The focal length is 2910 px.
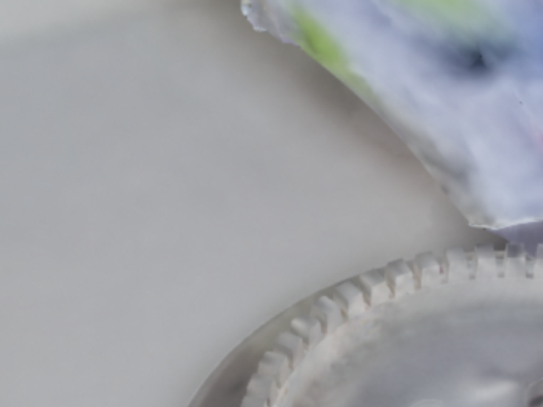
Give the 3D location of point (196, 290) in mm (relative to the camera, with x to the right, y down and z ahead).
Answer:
(-15, 18, 590)

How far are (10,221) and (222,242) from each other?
0.045 m

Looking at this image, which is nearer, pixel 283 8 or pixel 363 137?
pixel 283 8

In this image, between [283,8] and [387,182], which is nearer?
[283,8]

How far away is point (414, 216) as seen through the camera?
605mm

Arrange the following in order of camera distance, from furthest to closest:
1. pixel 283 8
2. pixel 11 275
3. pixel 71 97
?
pixel 71 97, pixel 11 275, pixel 283 8

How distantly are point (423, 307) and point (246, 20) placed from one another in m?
0.109

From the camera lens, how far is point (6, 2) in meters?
0.648

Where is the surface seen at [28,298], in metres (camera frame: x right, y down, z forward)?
(-0.049, 0.019, 0.590)

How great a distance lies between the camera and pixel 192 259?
0.597 metres

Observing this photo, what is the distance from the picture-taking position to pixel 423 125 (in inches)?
22.09

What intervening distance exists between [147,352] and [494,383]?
0.070m

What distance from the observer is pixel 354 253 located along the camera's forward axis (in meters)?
0.597

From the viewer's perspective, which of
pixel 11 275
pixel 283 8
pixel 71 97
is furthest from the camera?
pixel 71 97

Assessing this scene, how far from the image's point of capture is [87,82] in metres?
0.639

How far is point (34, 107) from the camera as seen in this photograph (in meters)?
0.634

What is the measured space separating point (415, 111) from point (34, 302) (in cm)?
9.0

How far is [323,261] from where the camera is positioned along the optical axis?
0.596 meters

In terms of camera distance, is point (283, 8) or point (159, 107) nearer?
point (283, 8)

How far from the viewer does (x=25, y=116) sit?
631 mm

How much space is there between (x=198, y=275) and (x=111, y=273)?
0.018 m

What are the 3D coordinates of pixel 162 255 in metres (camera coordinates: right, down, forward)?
(-0.022, 0.011, 0.598)

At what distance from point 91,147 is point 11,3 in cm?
4.5
